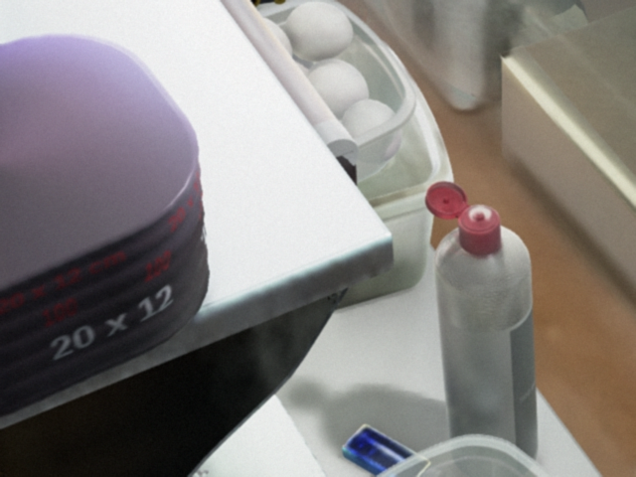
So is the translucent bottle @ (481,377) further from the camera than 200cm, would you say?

No

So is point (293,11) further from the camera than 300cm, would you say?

No

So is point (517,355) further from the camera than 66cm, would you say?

Yes

